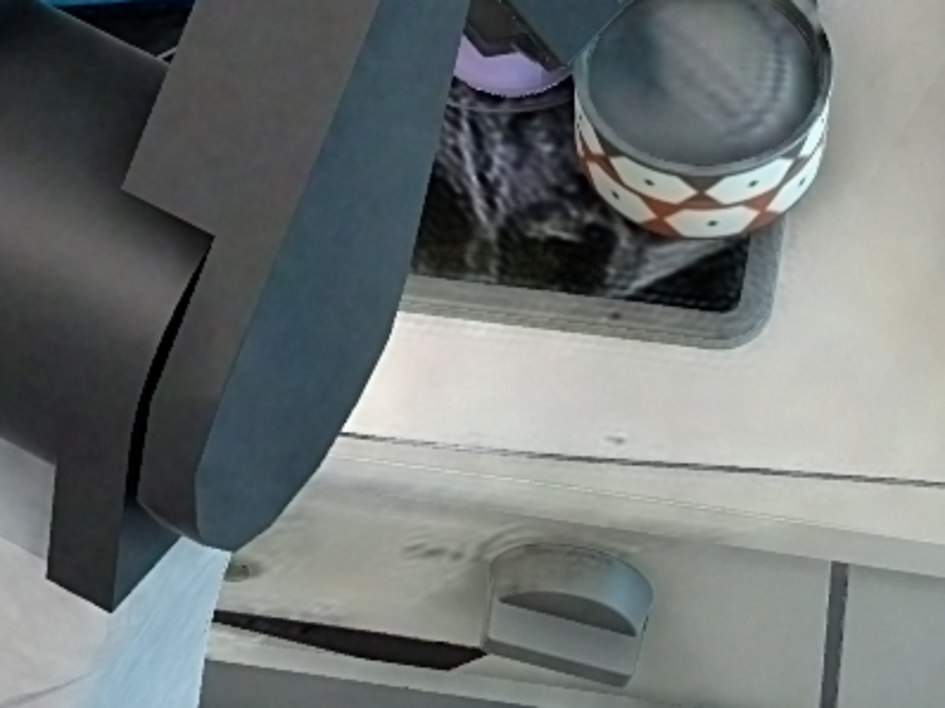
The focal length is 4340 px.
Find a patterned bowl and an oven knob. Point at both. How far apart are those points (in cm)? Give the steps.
Patterned bowl: pixel (668, 212), depth ≈ 106.1 cm
Oven knob: pixel (535, 616), depth ≈ 108.3 cm
Gap across the image ≈ 10.6 cm
Depth gap = 108.3 - 106.1 = 2.2 cm
Straight-line distance = √(gap across the image² + depth gap²) = √(10.6² + 2.2²) = 10.8 cm
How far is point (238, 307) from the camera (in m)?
0.615
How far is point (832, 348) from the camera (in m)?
1.058
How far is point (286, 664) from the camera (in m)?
1.154
